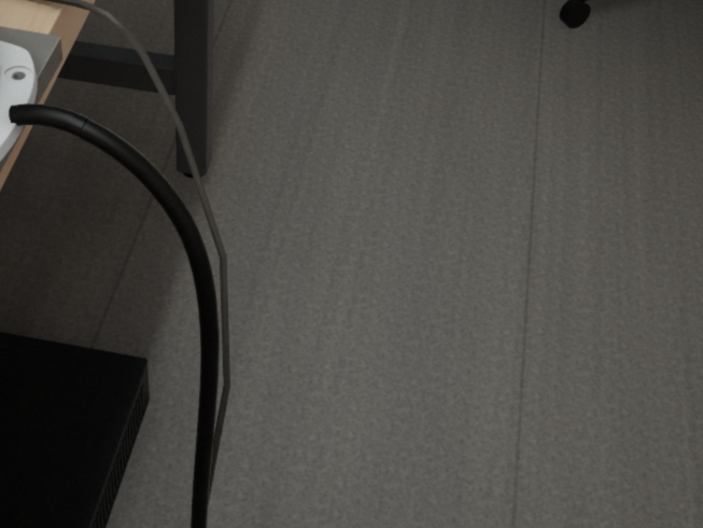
**Question:** What is the distance between the camera and point 515,169 in metres? A rough figure will do.
**Answer:** 2.0 m

**Question:** Which is at a greater distance from the camera, point 181,355 or point 236,116?
**Answer:** Point 236,116

**Question:** Estimate the distance from the camera to point 50,148. [metres] A rough figure will do.
**Answer:** 1.9 m

**Question:** distance point 236,116 and point 515,169
[metres] A rough figure will do.
**Answer:** 0.5 m

**Question:** So how far away from us is point 179,294 in this picture in metres? A rough figure will do.
**Answer:** 1.7 m

**Question:** How far back from the lens is point 383,84 in metres? A rough figure will do.
**Answer:** 2.1 m

**Question:** What distance is point 99,49 from the camera at in metres? A rough figure will do.
**Answer:** 1.7 m

**Question:** Next, the distance between point 181,355 and point 99,49. [metres] A rough figure will do.
**Answer:** 0.5 m

